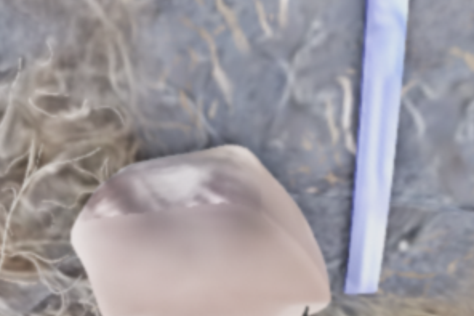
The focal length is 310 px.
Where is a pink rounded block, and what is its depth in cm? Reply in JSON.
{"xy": [188, 271], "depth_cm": 19.2}
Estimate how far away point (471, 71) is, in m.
0.221
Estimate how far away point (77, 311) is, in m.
0.280
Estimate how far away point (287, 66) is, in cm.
21.9
